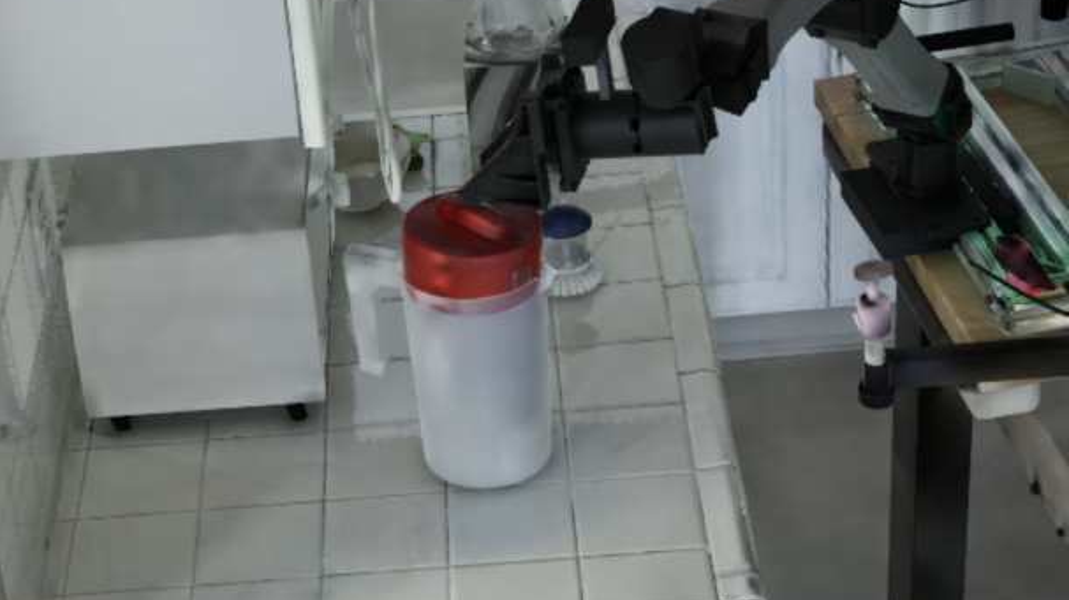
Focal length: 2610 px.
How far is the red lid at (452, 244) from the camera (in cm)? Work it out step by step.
Actual span ~ 12.0 cm
Endpoints: (401, 244), (542, 244)
Apparent span = 542 - 401 = 141 px
Depth = focal length * actual span / apparent span = 2610 * 12.0 / 141 = 222.1 cm
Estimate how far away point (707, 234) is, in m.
3.980
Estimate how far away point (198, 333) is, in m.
2.396
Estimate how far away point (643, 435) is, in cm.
238.9
